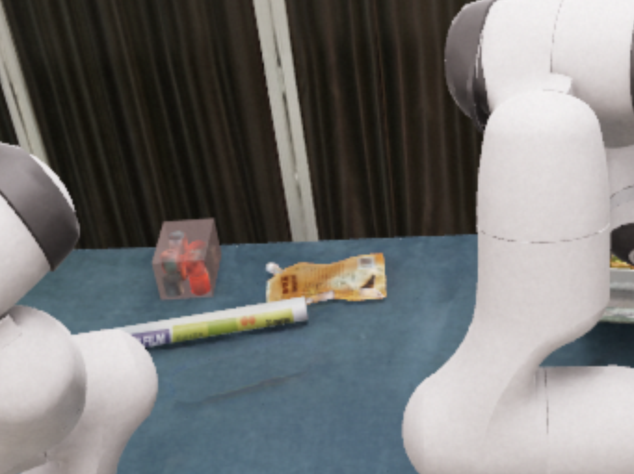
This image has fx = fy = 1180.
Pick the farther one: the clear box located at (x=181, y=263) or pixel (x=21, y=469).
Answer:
The clear box located at (x=181, y=263) is the farther one.
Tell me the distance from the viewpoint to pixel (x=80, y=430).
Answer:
About 1126mm from the camera.
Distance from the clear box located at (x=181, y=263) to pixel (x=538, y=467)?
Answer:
About 933mm, straight-line.
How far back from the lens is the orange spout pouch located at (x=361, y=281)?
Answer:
I'd say 1821mm.
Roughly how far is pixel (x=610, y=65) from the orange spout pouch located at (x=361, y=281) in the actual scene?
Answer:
904mm
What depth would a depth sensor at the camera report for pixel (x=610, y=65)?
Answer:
956mm.
